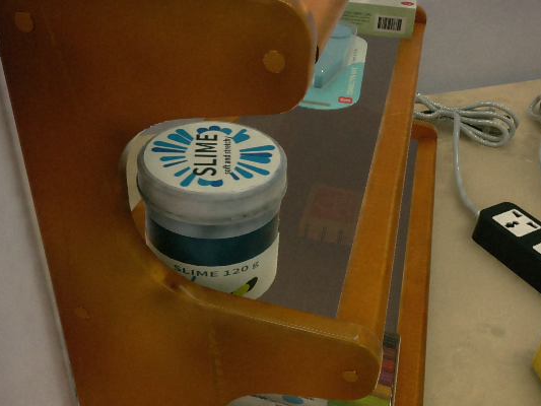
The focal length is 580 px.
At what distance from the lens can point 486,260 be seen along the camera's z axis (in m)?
0.559

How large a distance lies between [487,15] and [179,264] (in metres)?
0.750

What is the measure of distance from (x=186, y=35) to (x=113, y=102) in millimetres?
39

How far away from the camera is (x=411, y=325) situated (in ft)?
1.478

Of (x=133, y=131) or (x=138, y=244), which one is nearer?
(x=133, y=131)

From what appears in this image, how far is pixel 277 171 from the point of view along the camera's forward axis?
248 mm

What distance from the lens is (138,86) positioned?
0.195 meters

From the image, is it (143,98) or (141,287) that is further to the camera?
(141,287)

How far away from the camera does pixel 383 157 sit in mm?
389

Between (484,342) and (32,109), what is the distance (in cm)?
39.8

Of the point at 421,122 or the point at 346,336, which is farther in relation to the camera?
the point at 421,122

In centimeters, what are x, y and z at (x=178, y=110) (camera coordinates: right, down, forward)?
(-3.1, -3.1, 19.6)

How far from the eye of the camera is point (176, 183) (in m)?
0.236

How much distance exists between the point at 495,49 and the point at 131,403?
31.24 inches

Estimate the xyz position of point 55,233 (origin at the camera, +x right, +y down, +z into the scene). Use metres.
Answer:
(-0.089, 0.013, 0.245)

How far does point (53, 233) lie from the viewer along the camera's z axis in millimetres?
246

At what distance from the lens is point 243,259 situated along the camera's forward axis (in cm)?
25.5
